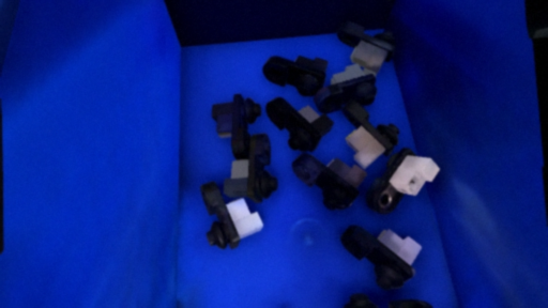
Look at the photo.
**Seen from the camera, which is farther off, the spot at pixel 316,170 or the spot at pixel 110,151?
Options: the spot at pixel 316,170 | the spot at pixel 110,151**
the spot at pixel 316,170

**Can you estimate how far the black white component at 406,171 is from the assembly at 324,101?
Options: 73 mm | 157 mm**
73 mm

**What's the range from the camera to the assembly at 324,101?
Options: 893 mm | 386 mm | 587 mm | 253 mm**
253 mm

